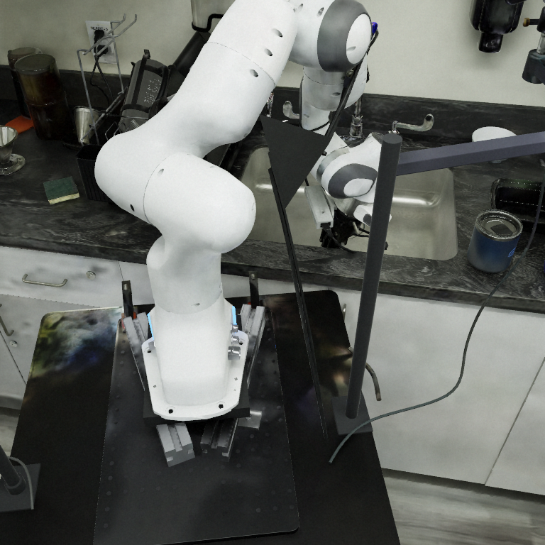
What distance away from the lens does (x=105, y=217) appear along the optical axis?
141.4 centimetres

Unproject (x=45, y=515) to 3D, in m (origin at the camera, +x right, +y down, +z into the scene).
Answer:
(-0.347, 0.372, 0.925)

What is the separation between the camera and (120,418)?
103.4 centimetres

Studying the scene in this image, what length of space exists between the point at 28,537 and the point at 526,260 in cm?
107.2

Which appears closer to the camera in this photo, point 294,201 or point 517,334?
point 517,334

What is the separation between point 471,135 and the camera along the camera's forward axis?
1640 millimetres

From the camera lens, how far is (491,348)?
4.397 ft

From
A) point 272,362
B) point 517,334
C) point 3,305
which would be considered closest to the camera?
point 272,362

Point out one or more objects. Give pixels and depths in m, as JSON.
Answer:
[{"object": "black dish rack", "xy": [108, 129], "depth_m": 1.463}, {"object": "brown container", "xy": [35, 80], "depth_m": 1.536}]

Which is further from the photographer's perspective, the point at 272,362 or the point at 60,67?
the point at 60,67

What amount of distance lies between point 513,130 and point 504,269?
536 millimetres

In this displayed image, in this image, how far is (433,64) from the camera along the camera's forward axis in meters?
1.543

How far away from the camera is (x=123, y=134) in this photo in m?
0.839

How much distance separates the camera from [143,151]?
0.800m

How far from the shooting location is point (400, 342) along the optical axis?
4.528 ft

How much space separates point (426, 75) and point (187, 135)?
96.5cm

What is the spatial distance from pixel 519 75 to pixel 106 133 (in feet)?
3.405

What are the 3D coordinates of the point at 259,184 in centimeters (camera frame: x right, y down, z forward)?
(-3.7, -24.9, 171.8)
